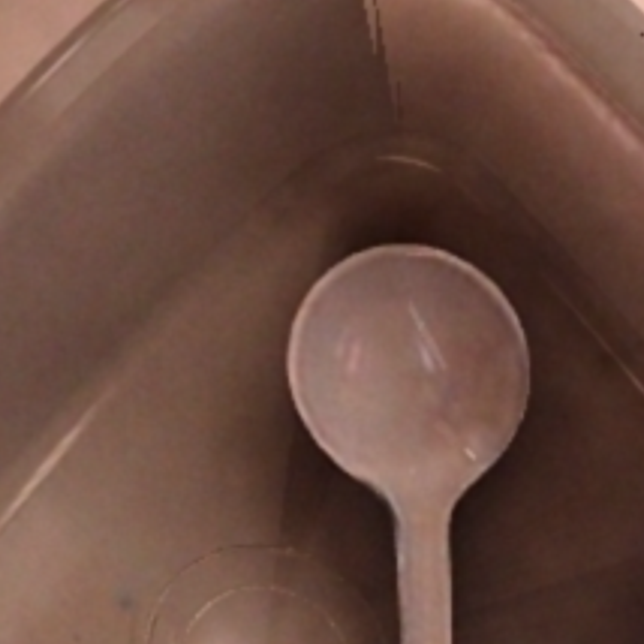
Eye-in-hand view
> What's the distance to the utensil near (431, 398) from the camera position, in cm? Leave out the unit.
12.4
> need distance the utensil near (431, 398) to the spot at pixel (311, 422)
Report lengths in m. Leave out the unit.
0.022
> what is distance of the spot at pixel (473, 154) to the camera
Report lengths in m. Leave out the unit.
0.142
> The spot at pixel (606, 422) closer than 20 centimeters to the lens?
yes
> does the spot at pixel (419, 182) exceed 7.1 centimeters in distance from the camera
yes
